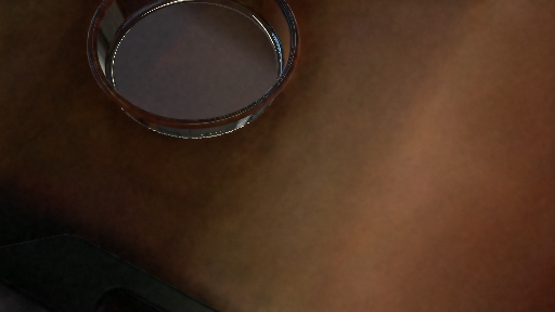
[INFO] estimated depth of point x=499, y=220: 27.9 centimetres
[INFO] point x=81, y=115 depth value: 29.3 centimetres
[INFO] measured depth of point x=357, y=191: 28.3 centimetres
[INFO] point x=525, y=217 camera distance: 28.0 centimetres
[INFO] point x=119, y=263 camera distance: 25.1 centimetres
